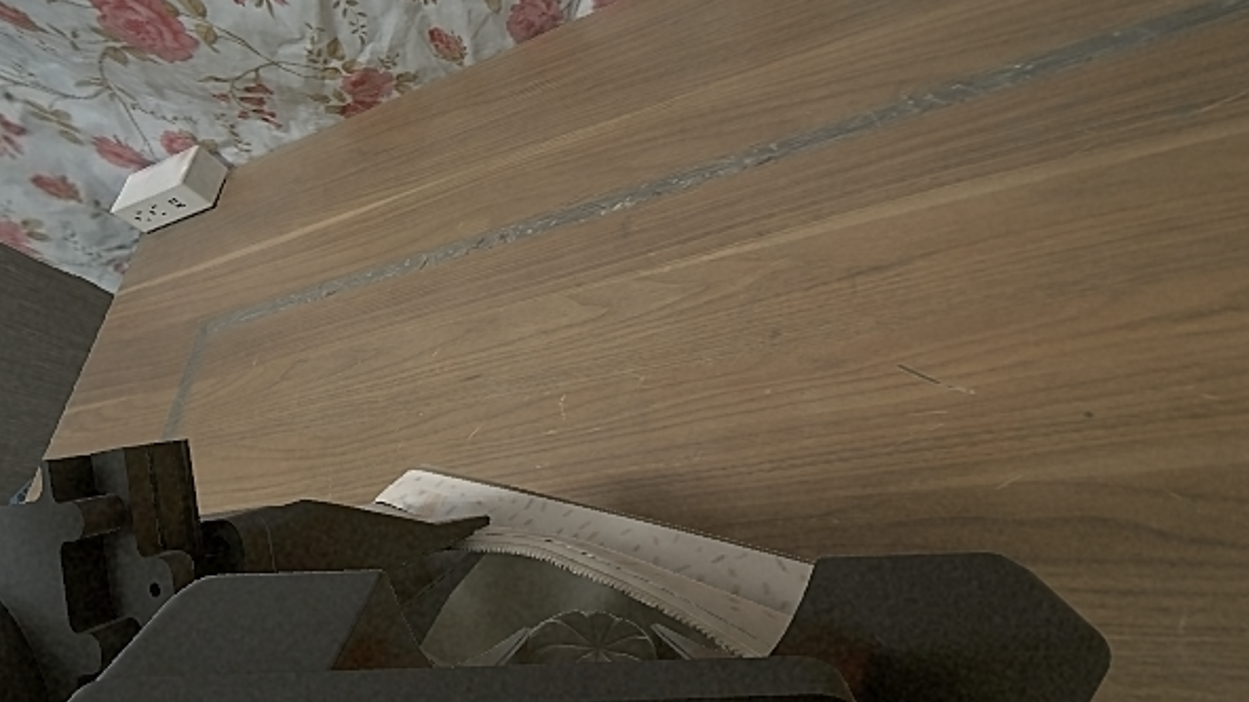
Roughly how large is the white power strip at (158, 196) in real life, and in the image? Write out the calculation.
Real span ≈ 15.5 cm
Endpoints: (116, 214), (225, 168)
Apparent span = √((225 - 116)² + (214 - 168)²) = 118 px
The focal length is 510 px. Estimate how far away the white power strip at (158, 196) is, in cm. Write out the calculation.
Distance = focal length · real span / apparent span = 510 · 15.5 / 118 = 67.0 cm
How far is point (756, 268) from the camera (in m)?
0.35
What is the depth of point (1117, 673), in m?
0.21
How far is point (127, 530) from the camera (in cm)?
8.1
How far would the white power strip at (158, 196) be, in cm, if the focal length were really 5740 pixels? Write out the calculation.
Distance = focal length · real span / apparent span = 5740 · 15.5 / 118 = 754.0 cm
